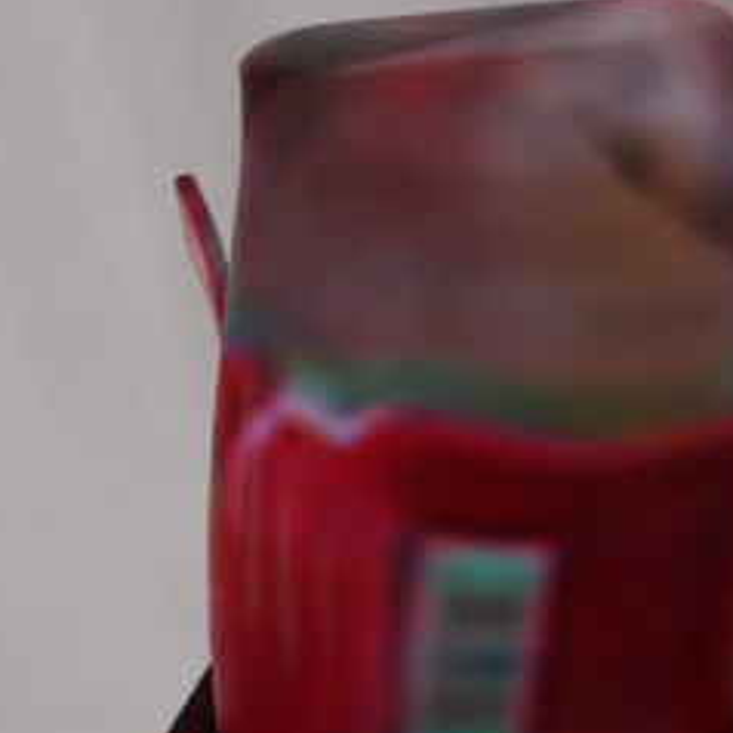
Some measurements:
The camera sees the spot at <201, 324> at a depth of 0.47 m.
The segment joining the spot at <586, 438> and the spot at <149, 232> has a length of 0.37 m.
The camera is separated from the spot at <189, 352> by 0.48 m.
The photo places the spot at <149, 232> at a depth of 0.48 m.
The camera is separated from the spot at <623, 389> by 0.13 m.
